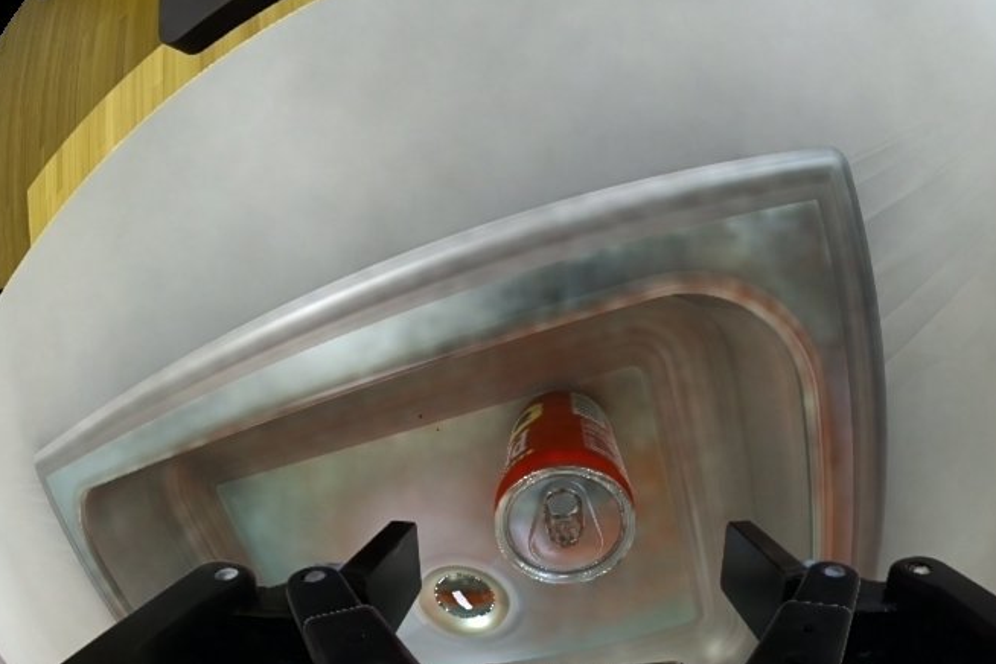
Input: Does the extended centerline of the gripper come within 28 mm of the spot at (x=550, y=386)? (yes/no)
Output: no
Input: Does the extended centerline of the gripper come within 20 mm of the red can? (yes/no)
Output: yes
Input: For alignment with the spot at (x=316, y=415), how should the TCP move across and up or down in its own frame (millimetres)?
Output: Aligning the claw with the spot at (x=316, y=415) in the tool frame takes 150 mm left and 24 mm up.
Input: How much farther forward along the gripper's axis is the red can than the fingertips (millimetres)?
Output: Looking down the gripper's axis, the fingertips are behind the red can by 33 mm.
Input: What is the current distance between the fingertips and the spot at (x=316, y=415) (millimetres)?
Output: The straight-line distance between the gripper tips and the spot at (x=316, y=415) is 193 mm.
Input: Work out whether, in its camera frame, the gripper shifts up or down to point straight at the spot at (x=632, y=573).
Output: In my own camera frame, to point at the spot at (x=632, y=573) I have to go down.
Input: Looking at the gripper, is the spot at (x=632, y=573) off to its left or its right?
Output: To reach the spot at (x=632, y=573), the hand has to go right.
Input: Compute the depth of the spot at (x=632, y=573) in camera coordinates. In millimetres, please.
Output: From where the picture was taken, the spot at (x=632, y=573) is about 287 mm away.
